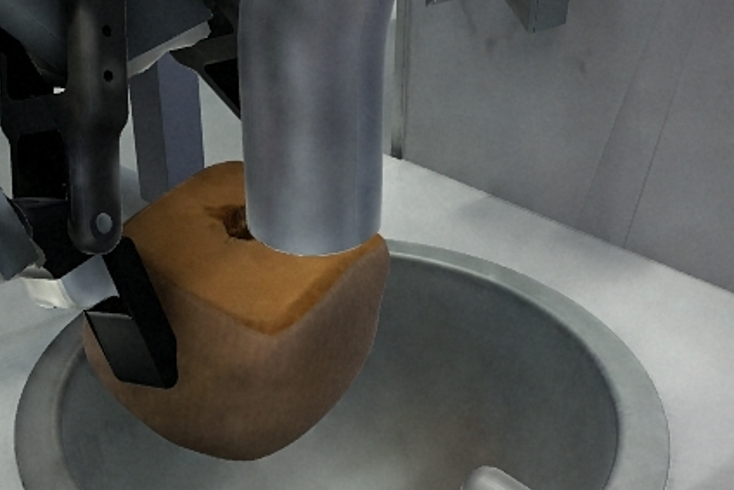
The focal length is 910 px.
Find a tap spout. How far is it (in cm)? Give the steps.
Location: (291, 142)
Opposite edges: (239, 78), (384, 98)
Apparent size = sqrt((384 - 239)^2 + (98 - 78)^2) = 146 px
Physical size: about 1.9 cm
Distance = focal length * physical size / apparent size = 910 * 1.9 / 146 = 11.8 cm
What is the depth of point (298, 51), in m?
0.109
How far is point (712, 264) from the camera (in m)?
0.277
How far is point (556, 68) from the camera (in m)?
0.301
